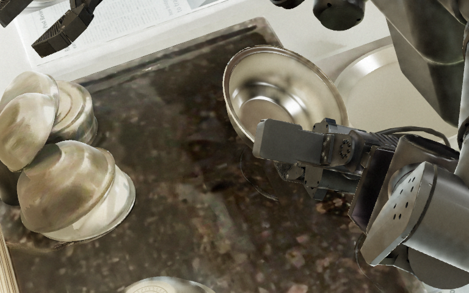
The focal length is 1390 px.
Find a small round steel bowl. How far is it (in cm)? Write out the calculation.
Position in the image: (32, 123)
Edge pixels: (27, 93), (27, 166)
Size in the image = 166 - 93 = 73 px
True size ≈ 10.5 cm
Distance = focal length · true size / size in the image = 1390 · 10.5 / 73 = 199.9 cm
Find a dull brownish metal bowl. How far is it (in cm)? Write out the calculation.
Position in the image: (49, 206)
Edge pixels: (24, 226), (95, 147)
Size in the image = √((95 - 24)² + (226 - 147)²) = 106 px
True size ≈ 14.9 cm
Distance = focal length · true size / size in the image = 1390 · 14.9 / 106 = 195.4 cm
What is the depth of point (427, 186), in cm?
122.5
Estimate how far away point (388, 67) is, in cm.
297.6
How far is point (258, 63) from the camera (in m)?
1.903
